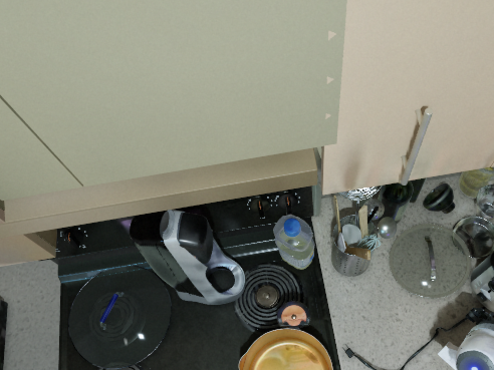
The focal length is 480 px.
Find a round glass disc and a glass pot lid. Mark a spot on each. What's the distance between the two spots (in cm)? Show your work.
Round glass disc: pixel (105, 328), depth ≈ 133.1 cm
Glass pot lid: pixel (433, 270), depth ≈ 136.5 cm
Difference in the image plane ≈ 92.5 cm
Depth difference = 136.5 - 133.1 = 3.4 cm
Straight-line distance = √(difference in the image plane² + depth difference²) = √(92.5² + 3.4²) = 92.6 cm
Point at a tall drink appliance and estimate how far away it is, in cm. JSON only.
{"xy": [158, 234], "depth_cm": 103.3}
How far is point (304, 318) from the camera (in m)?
1.189
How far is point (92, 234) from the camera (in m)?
1.280
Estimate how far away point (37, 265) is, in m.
1.545
